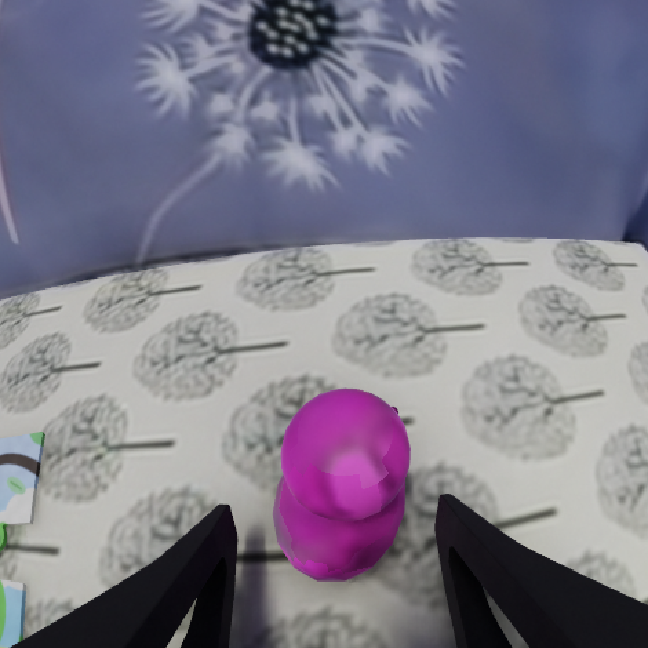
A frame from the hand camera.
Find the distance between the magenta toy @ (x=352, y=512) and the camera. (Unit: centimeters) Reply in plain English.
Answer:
9.4 centimetres from the camera.
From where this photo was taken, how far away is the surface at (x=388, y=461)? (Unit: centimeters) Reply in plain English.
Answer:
I'd say 9.4 centimetres.
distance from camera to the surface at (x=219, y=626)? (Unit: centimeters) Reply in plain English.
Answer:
I'd estimate 7.6 centimetres.
